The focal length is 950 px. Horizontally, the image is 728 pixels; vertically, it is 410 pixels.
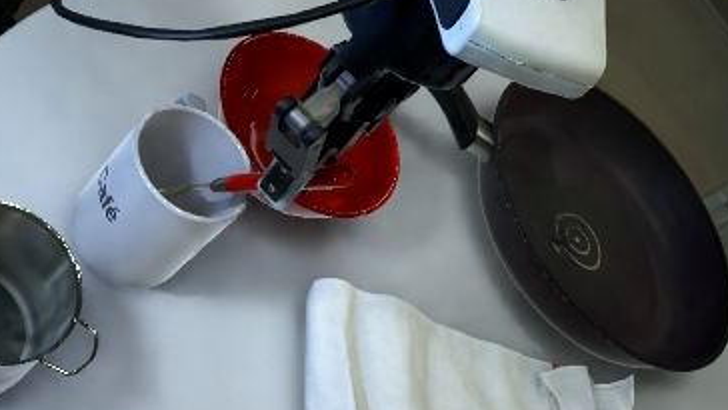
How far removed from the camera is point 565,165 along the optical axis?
3.255 feet

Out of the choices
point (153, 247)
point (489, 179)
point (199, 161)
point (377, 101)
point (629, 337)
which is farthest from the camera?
point (629, 337)

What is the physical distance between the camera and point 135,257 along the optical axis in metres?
0.570

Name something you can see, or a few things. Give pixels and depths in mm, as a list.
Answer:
- black frying pan [617,233]: 989 mm
- white cloth [379,379]: 657 mm
- white mug [131,253]: 567 mm
- red-handled utensil [241,183]: 542 mm
- steel pot [25,287]: 546 mm

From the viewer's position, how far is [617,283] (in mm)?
945

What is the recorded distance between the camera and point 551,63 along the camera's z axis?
0.358 meters

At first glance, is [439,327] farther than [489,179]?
No

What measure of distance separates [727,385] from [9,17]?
2.510 ft

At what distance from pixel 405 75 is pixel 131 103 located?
1.035 feet

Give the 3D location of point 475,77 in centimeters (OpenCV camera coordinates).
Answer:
(11.2, -13.0, 97.7)

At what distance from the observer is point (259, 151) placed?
72.8 cm

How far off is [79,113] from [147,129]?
98mm

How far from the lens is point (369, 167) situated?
2.472ft

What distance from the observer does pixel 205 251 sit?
0.655m

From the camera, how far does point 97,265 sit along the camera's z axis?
1.922 ft

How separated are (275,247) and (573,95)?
0.361m

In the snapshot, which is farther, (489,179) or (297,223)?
(489,179)

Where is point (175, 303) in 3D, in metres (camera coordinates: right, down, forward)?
(-0.125, 0.065, 0.619)
